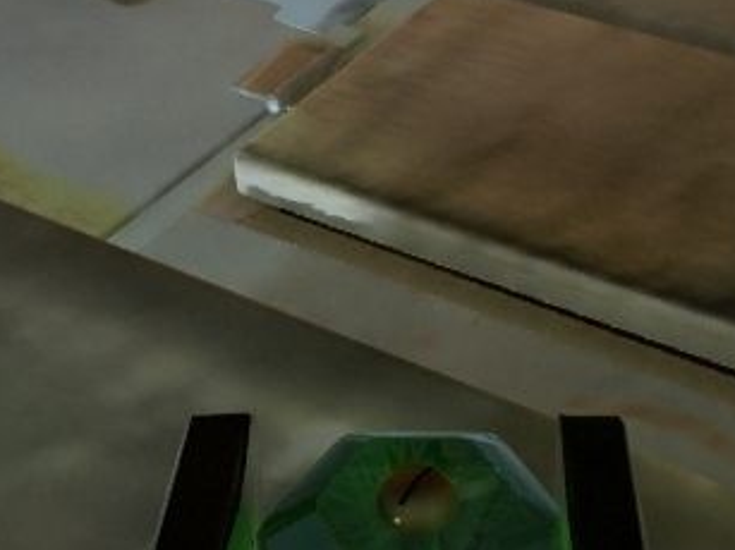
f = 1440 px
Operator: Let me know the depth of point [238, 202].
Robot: 522mm
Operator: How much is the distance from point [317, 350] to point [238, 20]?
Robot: 449mm
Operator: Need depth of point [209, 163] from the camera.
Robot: 542mm
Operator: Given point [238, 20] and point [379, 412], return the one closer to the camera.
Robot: point [379, 412]
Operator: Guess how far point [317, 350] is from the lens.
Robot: 193mm
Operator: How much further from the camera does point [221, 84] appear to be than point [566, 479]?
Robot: 445mm
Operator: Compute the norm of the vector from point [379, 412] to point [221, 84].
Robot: 414mm
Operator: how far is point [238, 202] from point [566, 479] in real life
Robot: 394mm
